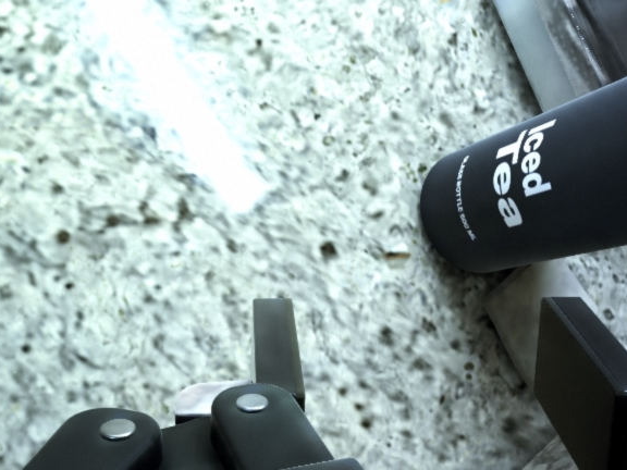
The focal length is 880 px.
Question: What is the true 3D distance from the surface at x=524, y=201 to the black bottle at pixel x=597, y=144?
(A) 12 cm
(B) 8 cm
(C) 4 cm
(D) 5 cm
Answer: D

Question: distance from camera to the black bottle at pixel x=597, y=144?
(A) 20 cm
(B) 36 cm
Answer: B

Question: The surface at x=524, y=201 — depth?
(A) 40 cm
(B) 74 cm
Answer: A

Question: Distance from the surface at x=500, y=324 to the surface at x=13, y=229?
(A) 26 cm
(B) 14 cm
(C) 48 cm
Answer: A

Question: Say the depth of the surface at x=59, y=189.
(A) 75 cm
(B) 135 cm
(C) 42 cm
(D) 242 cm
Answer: C

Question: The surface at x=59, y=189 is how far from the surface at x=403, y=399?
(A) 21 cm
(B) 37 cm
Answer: A

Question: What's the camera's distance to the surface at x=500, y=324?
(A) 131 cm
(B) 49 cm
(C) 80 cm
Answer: B

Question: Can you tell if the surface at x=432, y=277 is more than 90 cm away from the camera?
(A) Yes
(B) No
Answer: B

